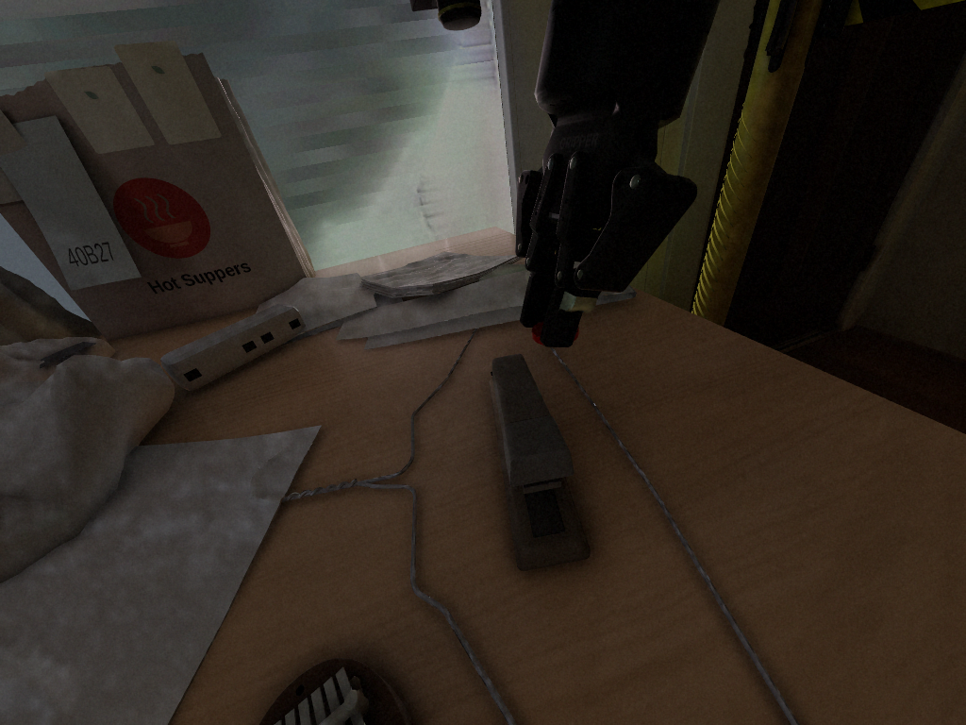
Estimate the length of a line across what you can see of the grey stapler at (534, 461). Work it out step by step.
Physical size: about 12.4 cm
Edge pixels: (514, 354), (555, 565)
Apparent size = sqrt((555 - 514)^2 + (565 - 354)^2) = 215 px
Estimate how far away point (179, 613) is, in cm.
15.4
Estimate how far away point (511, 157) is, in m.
0.658
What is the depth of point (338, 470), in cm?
21.4
